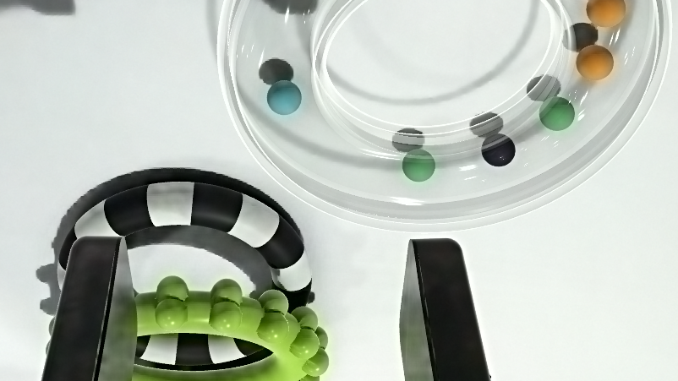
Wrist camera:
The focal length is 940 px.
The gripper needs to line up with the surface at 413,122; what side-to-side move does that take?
3.2 centimeters to the right
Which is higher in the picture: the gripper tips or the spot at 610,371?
The gripper tips
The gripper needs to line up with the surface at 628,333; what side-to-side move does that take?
9.5 centimeters to the right
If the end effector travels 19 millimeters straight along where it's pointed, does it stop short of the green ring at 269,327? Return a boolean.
True
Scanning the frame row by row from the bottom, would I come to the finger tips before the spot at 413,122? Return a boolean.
True
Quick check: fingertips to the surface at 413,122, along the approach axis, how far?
6.4 centimeters
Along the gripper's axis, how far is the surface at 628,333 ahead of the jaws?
6.4 centimeters
